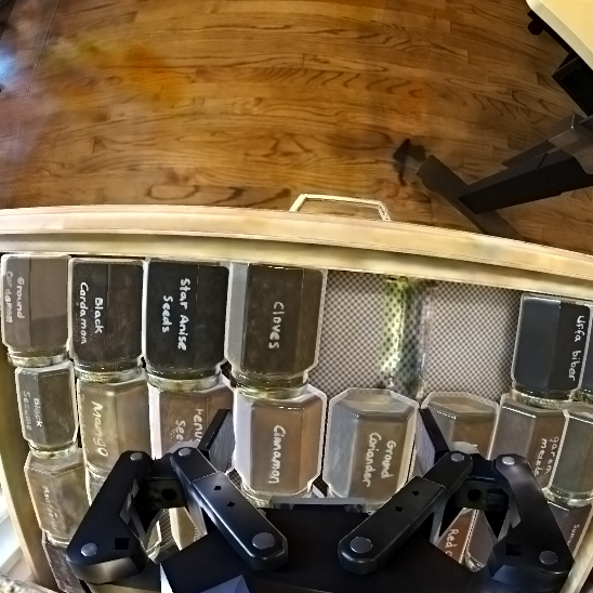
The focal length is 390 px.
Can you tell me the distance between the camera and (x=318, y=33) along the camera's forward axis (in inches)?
41.21

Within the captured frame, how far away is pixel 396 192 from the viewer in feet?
3.547

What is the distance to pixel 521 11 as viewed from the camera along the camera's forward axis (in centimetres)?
100.3

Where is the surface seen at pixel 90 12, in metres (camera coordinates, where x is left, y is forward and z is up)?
(0.814, 1.056, 1.083)

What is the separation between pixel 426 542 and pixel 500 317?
30.1 centimetres

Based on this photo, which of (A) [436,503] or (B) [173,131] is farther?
(B) [173,131]

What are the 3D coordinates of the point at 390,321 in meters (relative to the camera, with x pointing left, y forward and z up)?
(-0.084, 0.341, -0.023)

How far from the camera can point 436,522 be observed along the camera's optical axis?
0.102 m

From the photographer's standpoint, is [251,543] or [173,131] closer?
[251,543]

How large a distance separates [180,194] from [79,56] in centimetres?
72.7

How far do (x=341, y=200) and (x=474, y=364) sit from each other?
0.661 feet

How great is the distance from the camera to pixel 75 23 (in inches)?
41.77

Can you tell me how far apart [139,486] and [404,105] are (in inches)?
47.59

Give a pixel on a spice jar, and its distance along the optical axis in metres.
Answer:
[274, 323], 0.272 metres

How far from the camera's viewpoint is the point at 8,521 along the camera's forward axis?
37.9 cm

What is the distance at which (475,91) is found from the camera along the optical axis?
3.424 ft

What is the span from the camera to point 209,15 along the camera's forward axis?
1051mm

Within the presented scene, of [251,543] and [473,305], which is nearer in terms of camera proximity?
[251,543]
